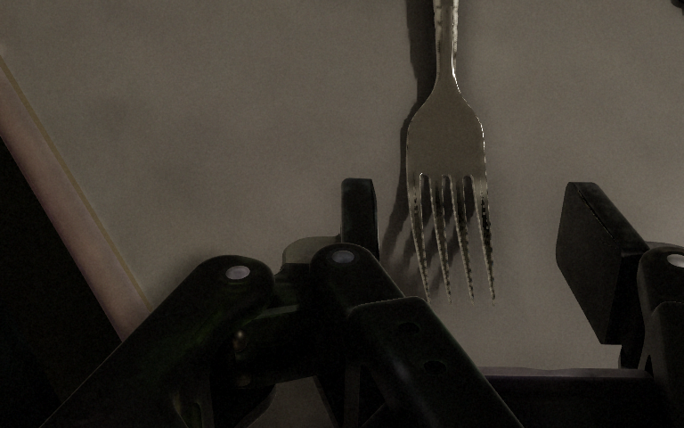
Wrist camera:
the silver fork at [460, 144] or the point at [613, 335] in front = The point at [613, 335]
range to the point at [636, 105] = 22.7 cm
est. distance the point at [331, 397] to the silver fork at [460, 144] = 11.5 cm
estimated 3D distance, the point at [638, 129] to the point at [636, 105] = 0.8 cm
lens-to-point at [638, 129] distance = 22.5 cm
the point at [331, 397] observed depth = 12.6 cm
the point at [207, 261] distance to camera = 12.3 cm
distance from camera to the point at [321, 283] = 12.0 cm
